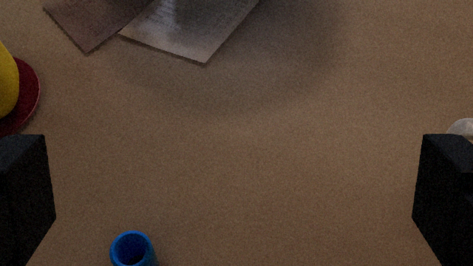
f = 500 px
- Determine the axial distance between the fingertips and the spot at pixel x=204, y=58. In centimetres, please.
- Approx. 33.7 centimetres
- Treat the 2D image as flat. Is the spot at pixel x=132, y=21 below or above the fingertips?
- Above
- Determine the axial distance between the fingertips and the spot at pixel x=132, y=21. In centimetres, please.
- Approx. 37.1 centimetres
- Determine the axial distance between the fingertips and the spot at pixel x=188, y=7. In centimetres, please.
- Approx. 38.8 centimetres
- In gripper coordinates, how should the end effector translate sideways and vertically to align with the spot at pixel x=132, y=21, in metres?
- Left: 0.093 metres, then down: 0.024 metres
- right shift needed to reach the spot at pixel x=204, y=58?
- Nope
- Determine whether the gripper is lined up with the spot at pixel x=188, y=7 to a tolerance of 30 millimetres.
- Nope
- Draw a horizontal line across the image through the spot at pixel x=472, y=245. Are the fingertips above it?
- Yep
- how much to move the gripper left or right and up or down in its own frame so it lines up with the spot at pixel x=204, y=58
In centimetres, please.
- Left: 2.7 centimetres, then down: 5.1 centimetres
